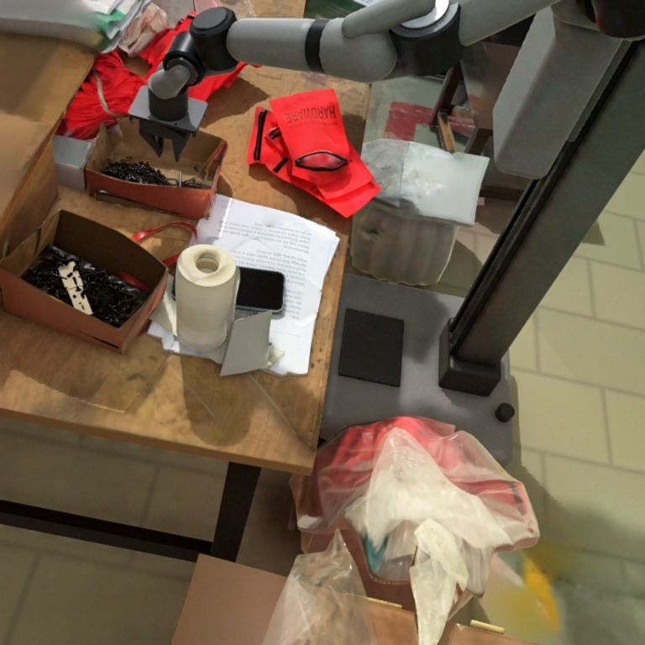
- Can you tell how far the red pouch @ [326, 144] is from the camera? No need to be exact.
- About 1.3 meters.
- Which is at less depth: the spot at pixel [351, 364] or the spot at pixel [168, 55]?
- The spot at pixel [168, 55].
- Need the closer of the spot at pixel [442, 343] and the brown box @ [236, 601] to the camera.
- The brown box @ [236, 601].
- If you stretched a string from the spot at pixel [272, 144] straight to the red pouch @ [326, 144], how long would it be? No need to be exact.
- About 0.1 meters.
- Taking 1 meter as the threshold, is the spot at pixel [272, 144] beyond it from the camera?
- Yes.
- Estimate the camera's range to the spot at pixel [336, 106]. No need to be exact.
- About 1.4 meters.
- Under 1.9 meters from the camera, the spot at pixel [482, 60]?
- No.
